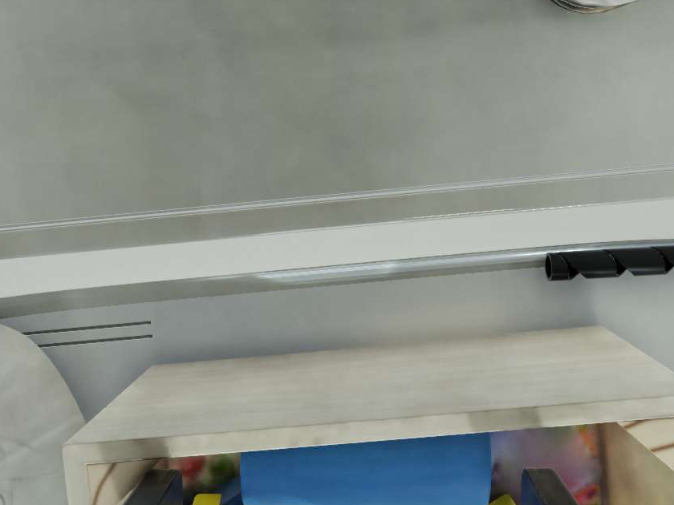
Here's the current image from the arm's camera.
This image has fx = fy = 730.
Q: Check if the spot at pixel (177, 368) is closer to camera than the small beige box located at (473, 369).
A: No
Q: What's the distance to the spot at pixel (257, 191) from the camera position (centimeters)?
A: I'd say 21.2 cm.
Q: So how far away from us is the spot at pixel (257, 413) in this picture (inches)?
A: It's 6.3 in away.
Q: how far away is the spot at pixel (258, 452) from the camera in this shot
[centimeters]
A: I'd say 17.5 cm.
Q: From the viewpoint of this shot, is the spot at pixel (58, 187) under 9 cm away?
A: No
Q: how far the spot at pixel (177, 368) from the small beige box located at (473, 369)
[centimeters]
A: About 8.4 cm, straight-line.
